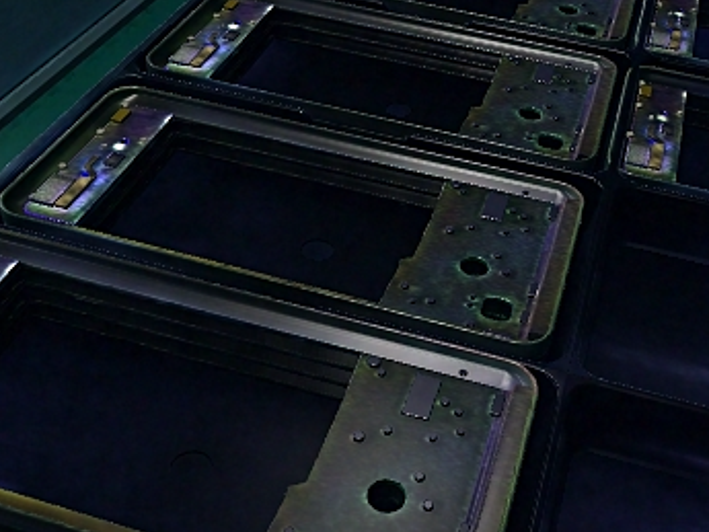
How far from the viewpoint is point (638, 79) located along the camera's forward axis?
1.225ft

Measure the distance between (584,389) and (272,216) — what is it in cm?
12.9

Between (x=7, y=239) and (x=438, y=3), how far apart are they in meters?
0.255

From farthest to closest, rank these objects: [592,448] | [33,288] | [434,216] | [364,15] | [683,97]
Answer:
[364,15] → [683,97] → [434,216] → [33,288] → [592,448]

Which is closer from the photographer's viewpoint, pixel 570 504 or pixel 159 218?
pixel 570 504

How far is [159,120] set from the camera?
0.339m

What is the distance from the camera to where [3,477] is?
0.802 feet

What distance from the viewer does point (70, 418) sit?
0.851 feet

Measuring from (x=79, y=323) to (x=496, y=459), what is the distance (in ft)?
0.433

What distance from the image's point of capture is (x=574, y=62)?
0.384 meters

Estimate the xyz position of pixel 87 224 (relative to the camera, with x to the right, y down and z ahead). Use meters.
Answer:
(-0.084, -0.013, 0.305)

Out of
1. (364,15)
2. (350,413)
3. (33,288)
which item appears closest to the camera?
(350,413)

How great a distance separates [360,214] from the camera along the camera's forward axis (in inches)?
12.98

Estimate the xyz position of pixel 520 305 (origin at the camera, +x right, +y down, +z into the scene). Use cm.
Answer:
(4.9, 1.1, 27.6)

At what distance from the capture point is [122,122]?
33.7cm

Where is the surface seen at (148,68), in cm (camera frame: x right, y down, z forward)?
(-7.7, -7.4, 36.2)

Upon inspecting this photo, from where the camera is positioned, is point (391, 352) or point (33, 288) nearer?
point (391, 352)

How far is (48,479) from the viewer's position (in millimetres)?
244

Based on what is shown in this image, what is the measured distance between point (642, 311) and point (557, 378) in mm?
66

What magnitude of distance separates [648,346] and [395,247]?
8.8 centimetres

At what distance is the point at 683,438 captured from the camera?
24.6 centimetres

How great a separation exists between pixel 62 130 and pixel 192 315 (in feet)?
0.320

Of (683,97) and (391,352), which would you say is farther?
(683,97)
